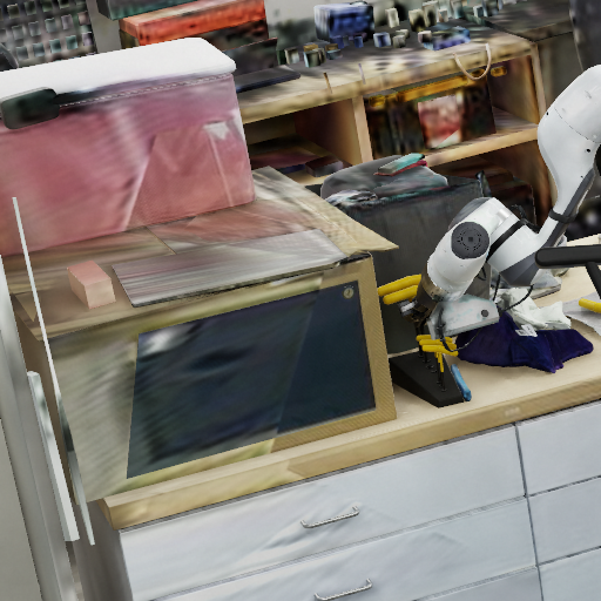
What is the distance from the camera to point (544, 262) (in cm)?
341.9

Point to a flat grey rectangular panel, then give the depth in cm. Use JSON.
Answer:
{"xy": [247, 260], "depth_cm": 393.8}

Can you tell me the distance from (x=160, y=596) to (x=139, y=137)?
0.928 metres

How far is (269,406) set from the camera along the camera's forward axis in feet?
12.768

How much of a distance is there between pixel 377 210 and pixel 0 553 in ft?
3.256

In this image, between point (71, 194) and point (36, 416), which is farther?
point (71, 194)

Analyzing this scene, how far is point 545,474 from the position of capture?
4.031 m

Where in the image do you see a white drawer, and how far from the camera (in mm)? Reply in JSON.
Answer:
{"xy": [153, 573], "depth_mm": 3857}

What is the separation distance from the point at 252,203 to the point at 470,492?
29.79 inches

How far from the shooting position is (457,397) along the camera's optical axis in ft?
13.101

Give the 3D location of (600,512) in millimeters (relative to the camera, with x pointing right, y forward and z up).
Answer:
(569, 4085, -402)

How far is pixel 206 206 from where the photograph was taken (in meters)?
4.298

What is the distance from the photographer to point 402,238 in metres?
4.281

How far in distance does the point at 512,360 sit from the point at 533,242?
350mm

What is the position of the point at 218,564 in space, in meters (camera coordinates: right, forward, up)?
(-0.147, 3.890, -0.476)

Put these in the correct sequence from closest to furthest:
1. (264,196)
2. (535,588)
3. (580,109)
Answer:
1. (580,109)
2. (535,588)
3. (264,196)

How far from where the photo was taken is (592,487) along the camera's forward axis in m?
4.066

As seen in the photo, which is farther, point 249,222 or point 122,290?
point 249,222

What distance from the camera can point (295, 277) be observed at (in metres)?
3.841
